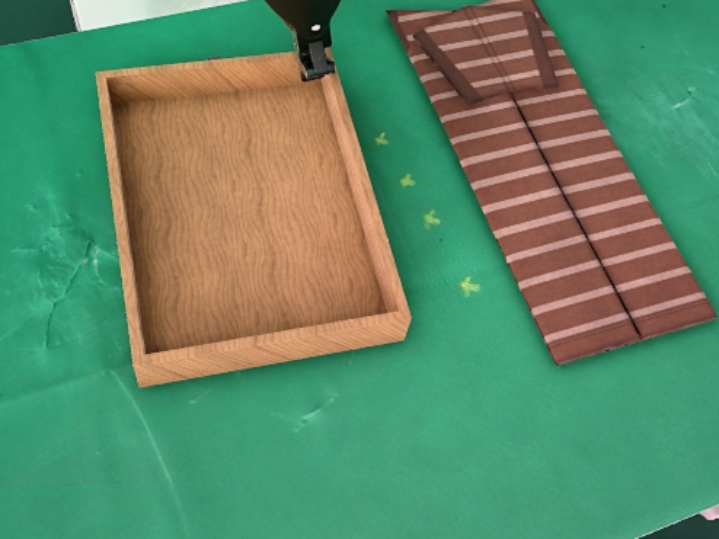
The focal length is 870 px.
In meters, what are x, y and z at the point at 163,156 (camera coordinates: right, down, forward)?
(-0.170, -0.098, 0.756)

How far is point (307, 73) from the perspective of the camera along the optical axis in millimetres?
677

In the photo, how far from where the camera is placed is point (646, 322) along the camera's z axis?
0.720 meters

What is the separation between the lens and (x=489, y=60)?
0.844 m

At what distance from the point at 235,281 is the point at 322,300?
0.072 m

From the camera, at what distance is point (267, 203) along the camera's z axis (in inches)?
29.27

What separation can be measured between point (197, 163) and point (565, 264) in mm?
328

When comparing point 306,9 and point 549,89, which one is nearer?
point 306,9

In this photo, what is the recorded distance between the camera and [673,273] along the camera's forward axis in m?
0.747

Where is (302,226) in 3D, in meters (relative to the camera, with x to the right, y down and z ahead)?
(-0.049, -0.036, 0.736)

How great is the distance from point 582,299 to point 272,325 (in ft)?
0.845

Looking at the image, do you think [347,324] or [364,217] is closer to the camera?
[347,324]

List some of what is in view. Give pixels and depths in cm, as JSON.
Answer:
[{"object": "box", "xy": [203, 204], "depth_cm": 73.6}, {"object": "striped shirt", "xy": [502, 79], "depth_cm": 83.3}]

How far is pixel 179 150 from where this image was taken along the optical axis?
76.1 cm

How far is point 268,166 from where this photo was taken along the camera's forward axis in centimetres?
76.3

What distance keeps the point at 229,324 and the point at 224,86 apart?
238 millimetres

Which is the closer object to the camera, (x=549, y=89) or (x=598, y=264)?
(x=598, y=264)

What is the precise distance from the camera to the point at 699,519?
134.7cm
